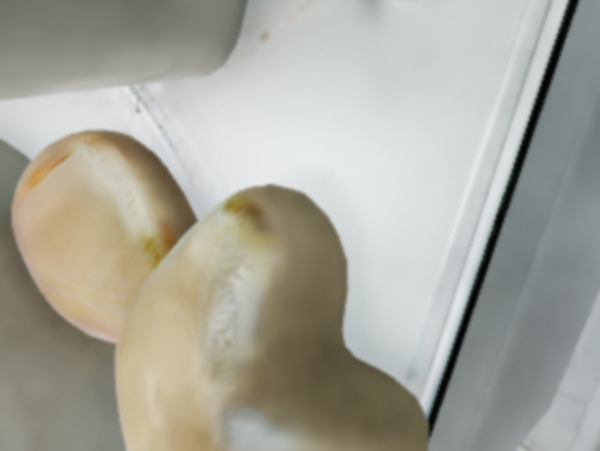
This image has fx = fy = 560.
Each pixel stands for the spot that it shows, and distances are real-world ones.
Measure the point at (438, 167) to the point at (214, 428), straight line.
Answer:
3.2 inches.
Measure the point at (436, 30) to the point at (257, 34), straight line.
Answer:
2.3 inches.
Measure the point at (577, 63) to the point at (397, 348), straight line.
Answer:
3.2 inches.
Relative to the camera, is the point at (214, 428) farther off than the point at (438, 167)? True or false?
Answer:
False.
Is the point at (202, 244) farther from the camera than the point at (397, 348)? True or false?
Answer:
False.
